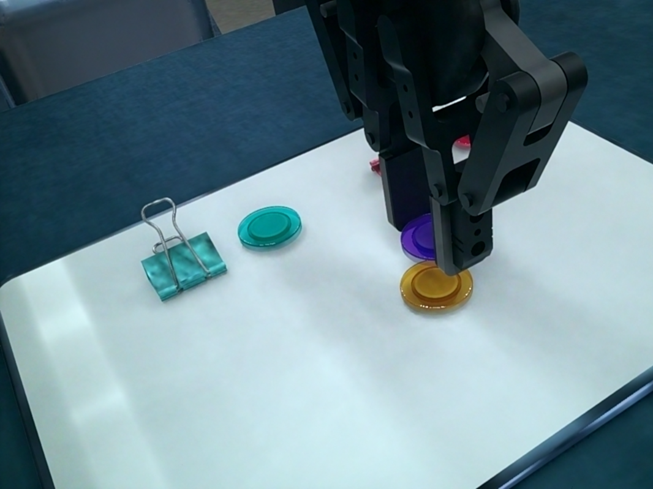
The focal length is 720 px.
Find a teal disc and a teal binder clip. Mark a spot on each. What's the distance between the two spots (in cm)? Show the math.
Teal disc: pixel (252, 229), depth ≈ 34.1 cm
Teal binder clip: pixel (199, 261), depth ≈ 32.3 cm
Difference in the image plane ≈ 2.5 cm
Depth difference = 34.1 − 32.3 = 1.8 cm
Straight-line distance = √(difference in the image plane² + depth difference²) = √(2.5² + 1.8²) = 3.1 cm
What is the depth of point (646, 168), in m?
0.355
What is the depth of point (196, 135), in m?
0.443
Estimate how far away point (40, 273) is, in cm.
34.5
